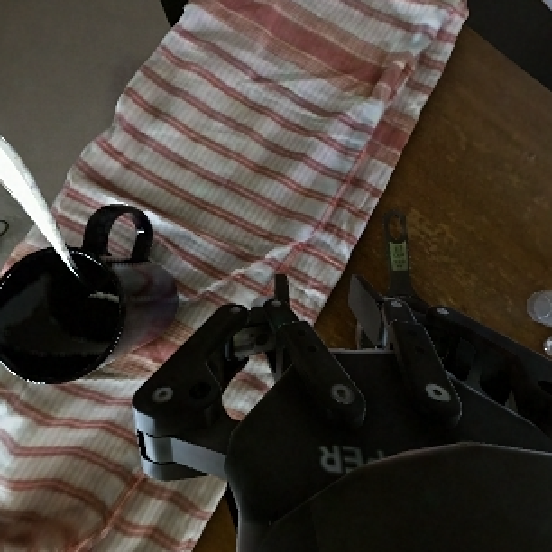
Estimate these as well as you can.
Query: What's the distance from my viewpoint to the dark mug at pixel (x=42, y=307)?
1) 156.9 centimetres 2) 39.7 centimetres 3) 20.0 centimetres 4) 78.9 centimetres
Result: 3)
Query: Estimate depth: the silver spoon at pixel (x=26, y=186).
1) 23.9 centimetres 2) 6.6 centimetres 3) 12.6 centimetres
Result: 3)
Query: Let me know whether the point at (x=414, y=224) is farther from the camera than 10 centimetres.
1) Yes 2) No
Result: 1)
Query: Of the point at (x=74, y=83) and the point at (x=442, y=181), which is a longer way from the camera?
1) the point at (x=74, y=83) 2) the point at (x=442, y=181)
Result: 1)
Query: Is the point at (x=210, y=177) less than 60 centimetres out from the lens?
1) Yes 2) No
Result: 1)
